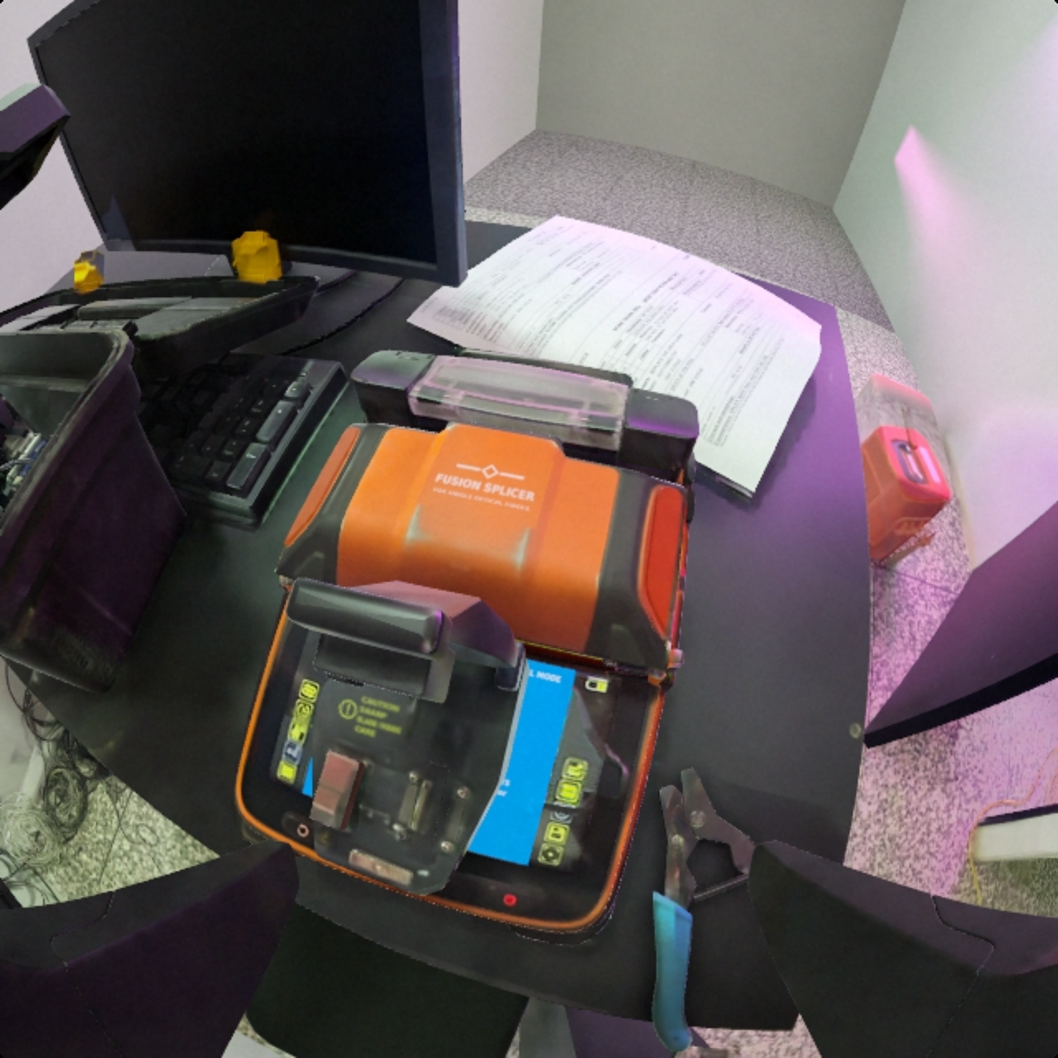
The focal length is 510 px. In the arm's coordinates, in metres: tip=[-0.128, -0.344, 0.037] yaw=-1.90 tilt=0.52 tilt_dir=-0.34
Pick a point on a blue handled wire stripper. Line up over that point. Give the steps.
Blue handled wire stripper: at (693, 810)
Going straight down, the gripper lands at: (523, 852)
Error right in the image ≈ 0.078 m
Error up in the image ≈ 0.010 m
Image right, in the arm's axes = (cos(yaw), sin(yaw)) = (cos(-1.90), sin(-1.90)) = (-0.323, -0.946)
Image up, in the arm's axes = (-sin(yaw), cos(yaw)) = (0.946, -0.323)
Move = error right * image right + error up * image up = 0.078 * (-0.323, -0.946) + 0.010 * (0.946, -0.323) = (-0.016, -0.077) m
New position = tip + move = (-0.128, -0.344) + (-0.016, -0.077) = (-0.144, -0.421) m
Length of the move = sqrt((-0.016)^2 + (-0.077)^2) = 0.079 m
Lined up to begin with (within 0.02 m)? 0.079 >= 0.02, so no
